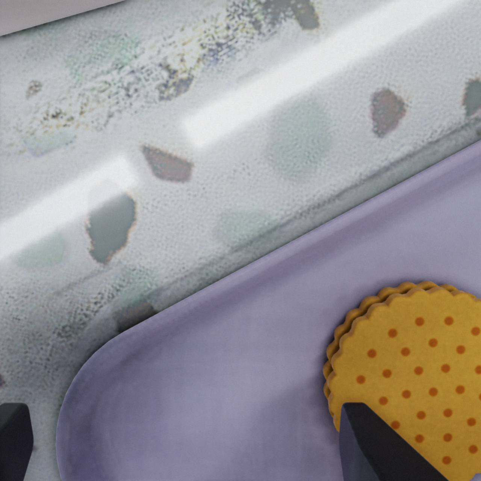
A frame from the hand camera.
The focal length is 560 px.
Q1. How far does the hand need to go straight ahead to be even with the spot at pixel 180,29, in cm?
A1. around 5.3cm

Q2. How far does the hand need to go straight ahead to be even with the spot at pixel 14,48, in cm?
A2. around 5.2cm

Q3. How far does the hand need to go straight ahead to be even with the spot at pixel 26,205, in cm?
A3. around 4.3cm

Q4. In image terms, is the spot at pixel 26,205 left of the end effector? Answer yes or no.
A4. yes

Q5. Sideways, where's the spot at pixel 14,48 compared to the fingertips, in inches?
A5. 1.7in left

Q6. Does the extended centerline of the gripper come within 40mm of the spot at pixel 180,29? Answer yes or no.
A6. no

